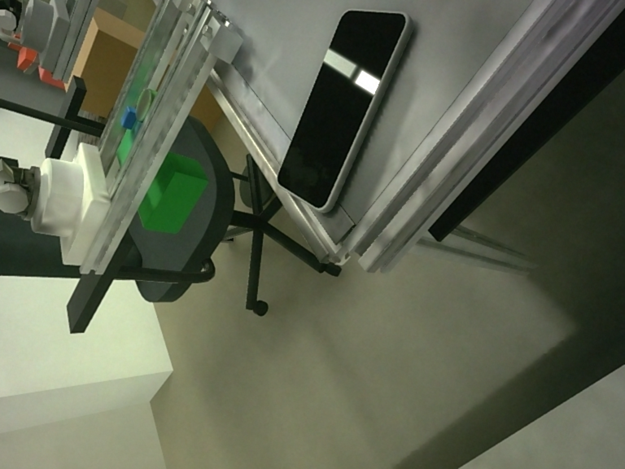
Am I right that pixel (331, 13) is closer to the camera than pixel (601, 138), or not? Yes.
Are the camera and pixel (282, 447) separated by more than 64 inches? No.
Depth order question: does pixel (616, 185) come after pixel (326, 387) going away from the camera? No.
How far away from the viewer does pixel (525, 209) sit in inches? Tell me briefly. That's 33.4 inches.
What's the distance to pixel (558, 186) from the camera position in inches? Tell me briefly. Around 31.9 inches.
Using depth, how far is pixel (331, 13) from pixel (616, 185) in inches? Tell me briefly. Roughly 29.9 inches in a straight line.
